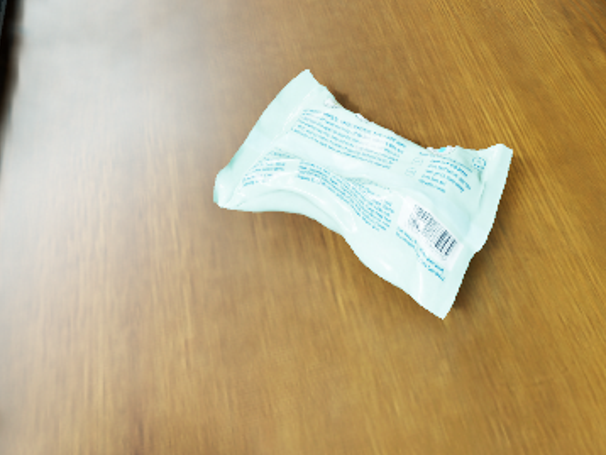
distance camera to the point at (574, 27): 395mm
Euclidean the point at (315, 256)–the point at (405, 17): 178mm
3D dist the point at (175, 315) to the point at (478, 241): 124mm
